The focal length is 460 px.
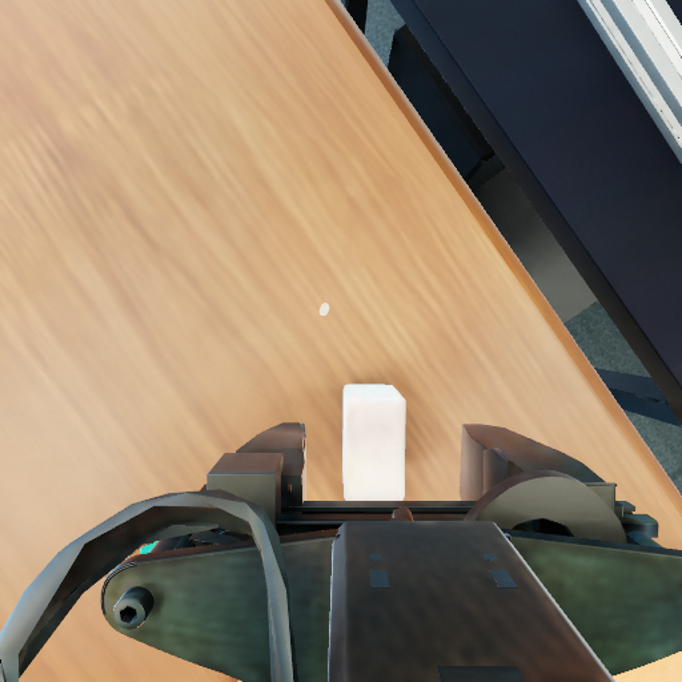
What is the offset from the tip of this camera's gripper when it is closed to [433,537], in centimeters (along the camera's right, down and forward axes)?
(0.1, -0.8, -6.8)

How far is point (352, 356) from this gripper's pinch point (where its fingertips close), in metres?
0.063

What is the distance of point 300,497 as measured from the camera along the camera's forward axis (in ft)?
0.315

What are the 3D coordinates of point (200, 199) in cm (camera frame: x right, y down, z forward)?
(-5.7, -5.8, 18.8)

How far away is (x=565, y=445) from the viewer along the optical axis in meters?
0.194

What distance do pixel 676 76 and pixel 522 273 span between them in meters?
0.126

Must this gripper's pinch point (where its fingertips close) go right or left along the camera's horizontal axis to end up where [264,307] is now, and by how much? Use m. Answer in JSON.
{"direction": "left", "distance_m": 0.044}

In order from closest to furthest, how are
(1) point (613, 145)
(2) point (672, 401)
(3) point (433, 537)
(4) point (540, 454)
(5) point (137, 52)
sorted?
(3) point (433, 537), (4) point (540, 454), (5) point (137, 52), (1) point (613, 145), (2) point (672, 401)

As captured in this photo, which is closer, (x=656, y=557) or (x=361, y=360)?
(x=656, y=557)

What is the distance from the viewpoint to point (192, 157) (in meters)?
0.188

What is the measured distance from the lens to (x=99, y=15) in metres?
0.185

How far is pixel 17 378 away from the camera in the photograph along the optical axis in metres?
0.191

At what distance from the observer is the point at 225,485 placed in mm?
86

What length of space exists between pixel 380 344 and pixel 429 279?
0.111ft

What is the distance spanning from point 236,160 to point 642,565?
7.18 inches

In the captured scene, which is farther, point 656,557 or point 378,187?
point 378,187

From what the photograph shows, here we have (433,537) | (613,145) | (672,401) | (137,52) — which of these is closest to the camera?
(433,537)

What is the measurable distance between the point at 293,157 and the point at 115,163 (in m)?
0.073

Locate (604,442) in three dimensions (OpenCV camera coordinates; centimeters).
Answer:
(11.1, 4.3, 19.4)

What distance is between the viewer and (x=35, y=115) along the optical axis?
0.186 metres

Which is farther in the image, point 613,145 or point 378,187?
point 613,145

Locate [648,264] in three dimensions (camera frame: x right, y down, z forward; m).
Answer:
(0.158, -0.040, 0.238)

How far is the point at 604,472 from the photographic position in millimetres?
194

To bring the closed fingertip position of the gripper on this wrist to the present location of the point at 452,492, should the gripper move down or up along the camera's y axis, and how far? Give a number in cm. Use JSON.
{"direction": "down", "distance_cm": 2.7}

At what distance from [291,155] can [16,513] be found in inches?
7.38

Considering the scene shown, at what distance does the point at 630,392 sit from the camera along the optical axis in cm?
43.4

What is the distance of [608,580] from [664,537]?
0.532 feet
